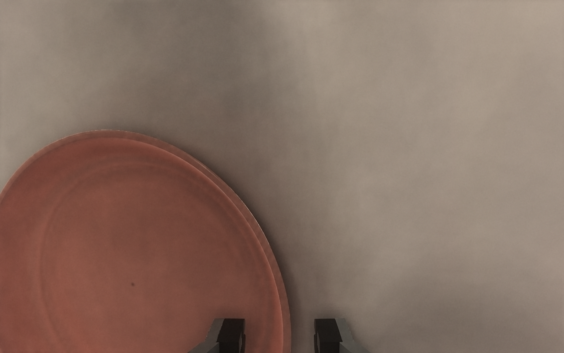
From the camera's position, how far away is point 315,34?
0.404ft

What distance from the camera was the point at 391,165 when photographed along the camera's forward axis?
12.1 cm

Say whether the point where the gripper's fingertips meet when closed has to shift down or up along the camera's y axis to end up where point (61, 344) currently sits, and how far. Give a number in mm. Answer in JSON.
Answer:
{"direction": "down", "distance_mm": 40}

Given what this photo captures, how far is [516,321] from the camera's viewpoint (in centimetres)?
11.5

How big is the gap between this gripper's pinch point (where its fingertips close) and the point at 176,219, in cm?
8.3

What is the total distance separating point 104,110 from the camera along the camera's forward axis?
0.15m

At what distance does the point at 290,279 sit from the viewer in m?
0.14

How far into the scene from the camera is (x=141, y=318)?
15.3 cm

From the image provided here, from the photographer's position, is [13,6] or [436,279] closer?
[436,279]

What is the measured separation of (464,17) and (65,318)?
0.30m

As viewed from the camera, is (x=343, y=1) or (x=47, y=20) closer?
(x=343, y=1)

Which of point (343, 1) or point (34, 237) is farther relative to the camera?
point (34, 237)

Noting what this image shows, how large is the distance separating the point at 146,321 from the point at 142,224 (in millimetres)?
64

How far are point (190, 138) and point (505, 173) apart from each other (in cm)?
16.3

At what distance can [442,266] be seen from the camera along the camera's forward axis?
0.12 meters

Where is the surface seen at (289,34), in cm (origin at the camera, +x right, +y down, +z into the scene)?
(0.4, -7.5, 12.6)

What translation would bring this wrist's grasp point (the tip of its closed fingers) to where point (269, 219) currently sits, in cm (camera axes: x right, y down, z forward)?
(-0.6, -5.2, 1.8)

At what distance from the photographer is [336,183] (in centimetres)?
12.7

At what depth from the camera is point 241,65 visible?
132mm

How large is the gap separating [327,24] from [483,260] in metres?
0.14

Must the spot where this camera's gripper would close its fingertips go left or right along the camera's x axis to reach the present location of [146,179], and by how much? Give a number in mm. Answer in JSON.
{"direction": "left", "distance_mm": 81}

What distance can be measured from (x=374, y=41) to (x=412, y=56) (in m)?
0.02

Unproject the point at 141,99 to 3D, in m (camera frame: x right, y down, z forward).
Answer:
(-0.086, -0.047, 0.146)

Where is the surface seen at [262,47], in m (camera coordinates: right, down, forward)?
(-0.011, -0.070, 0.129)
